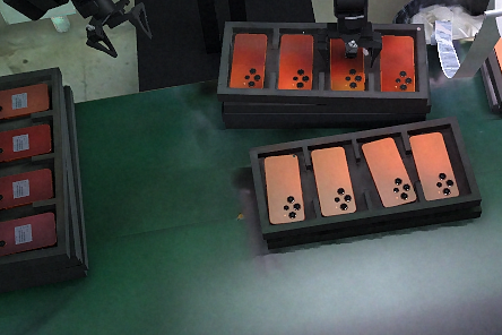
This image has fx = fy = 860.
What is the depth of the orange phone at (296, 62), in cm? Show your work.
True size ~ 7.7 cm
Edges: (279, 62), (311, 62)
Apparent size = 311 - 279 = 32 px
Depth = focal length * true size / apparent size = 860 * 7.7 / 32 = 206.9 cm
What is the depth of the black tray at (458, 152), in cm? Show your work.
True size ~ 48.8 cm
Edges: (255, 194), (470, 160)
Apparent size = sqrt((470 - 255)**2 + (194 - 160)**2) = 218 px
Depth = focal length * true size / apparent size = 860 * 48.8 / 218 = 192.5 cm
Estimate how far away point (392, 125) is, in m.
2.050
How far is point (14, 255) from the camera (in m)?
1.771
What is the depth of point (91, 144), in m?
2.096
